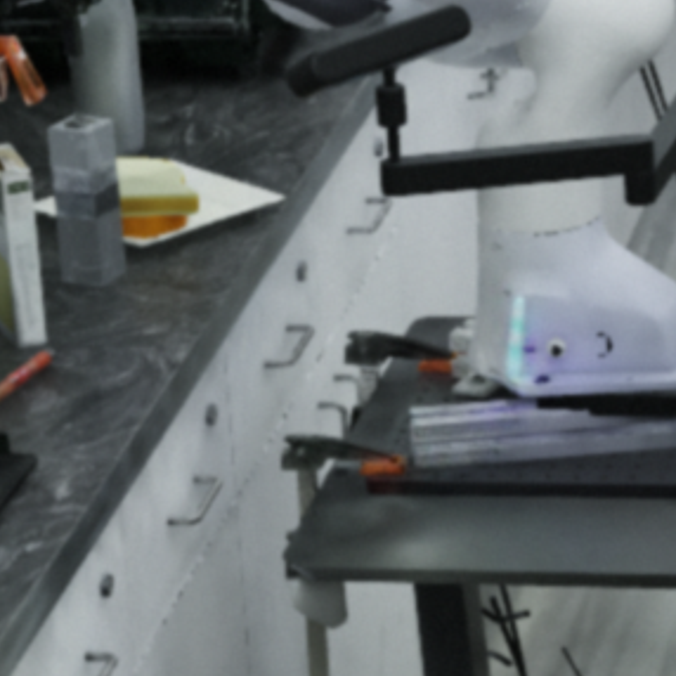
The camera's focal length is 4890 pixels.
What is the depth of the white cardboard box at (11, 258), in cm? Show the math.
Physical span ≈ 18.7 cm
Edge pixels: (1, 144), (19, 347)
Span in pixels = sqrt((19 - 1)^2 + (347 - 144)^2) = 204 px
Distance from the camera = focal length * physical span / span in pixels = 4890 * 18.7 / 204 = 448.2 cm
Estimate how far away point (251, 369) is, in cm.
466.3
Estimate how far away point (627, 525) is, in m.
4.23
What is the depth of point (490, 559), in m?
4.19
